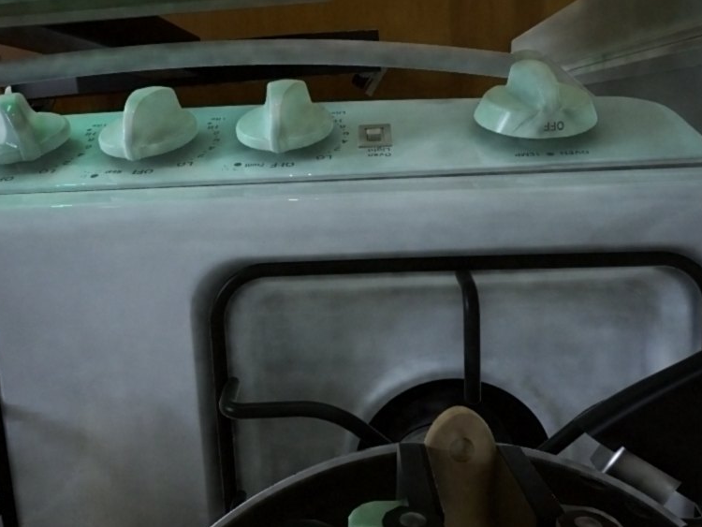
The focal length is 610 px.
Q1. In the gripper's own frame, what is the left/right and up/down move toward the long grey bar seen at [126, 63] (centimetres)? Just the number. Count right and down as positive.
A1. -17.9, -16.5

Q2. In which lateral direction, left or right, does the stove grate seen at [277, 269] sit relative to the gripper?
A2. left

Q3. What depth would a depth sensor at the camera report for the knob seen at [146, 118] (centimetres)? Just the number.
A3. 30.8

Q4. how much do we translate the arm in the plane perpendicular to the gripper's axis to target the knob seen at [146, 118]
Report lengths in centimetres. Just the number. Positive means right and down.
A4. -12.9, -11.3

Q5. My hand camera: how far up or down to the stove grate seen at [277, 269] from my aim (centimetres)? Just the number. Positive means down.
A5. -4.2

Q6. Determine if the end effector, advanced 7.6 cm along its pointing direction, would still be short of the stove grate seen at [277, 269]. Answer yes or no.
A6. yes

